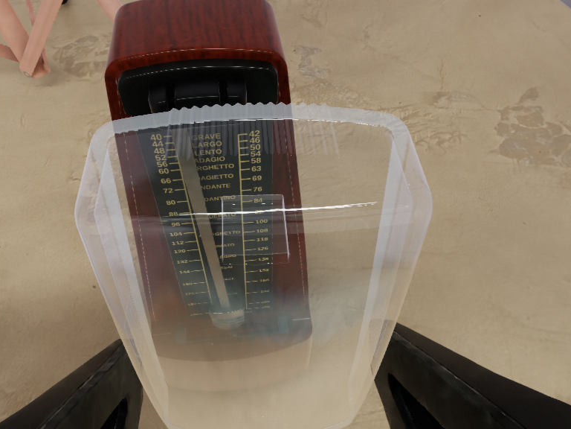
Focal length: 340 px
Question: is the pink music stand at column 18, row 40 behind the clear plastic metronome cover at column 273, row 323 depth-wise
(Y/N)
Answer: Y

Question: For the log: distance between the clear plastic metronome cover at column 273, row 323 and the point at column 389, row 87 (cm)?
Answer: 37.8

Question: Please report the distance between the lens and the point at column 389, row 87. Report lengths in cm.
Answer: 37.4

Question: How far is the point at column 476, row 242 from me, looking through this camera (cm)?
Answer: 28.5

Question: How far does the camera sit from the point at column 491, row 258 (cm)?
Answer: 27.9

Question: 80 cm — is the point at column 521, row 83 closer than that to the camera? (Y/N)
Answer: Y

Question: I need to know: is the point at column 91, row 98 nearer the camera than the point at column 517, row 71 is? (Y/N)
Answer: Y

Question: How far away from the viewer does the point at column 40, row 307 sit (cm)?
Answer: 22.2

